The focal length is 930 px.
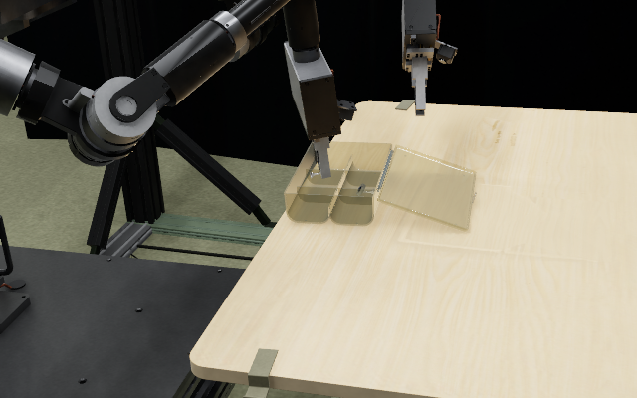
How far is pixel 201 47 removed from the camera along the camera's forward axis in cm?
101.2

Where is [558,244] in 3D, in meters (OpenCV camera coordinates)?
(0.300, 0.057, 1.156)

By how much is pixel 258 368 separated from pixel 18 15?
488 mm

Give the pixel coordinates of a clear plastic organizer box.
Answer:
[396, 170]

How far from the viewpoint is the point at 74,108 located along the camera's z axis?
898 mm

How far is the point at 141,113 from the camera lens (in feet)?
2.84

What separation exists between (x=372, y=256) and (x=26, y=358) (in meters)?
0.57

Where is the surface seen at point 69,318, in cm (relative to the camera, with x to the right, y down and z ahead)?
(-39.6, 19.0, 146.9)

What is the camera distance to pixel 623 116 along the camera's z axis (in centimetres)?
152.3

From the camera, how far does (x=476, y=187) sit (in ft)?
4.31

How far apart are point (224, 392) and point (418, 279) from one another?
50.9 centimetres

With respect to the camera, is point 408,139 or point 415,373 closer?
point 415,373

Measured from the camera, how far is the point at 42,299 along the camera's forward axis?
1.52 meters

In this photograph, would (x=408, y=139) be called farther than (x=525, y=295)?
Yes

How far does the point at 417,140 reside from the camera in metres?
1.48

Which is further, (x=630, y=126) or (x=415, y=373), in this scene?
(x=630, y=126)

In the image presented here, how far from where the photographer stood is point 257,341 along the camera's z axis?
100.0 cm

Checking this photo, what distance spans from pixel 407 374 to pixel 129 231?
5.561ft
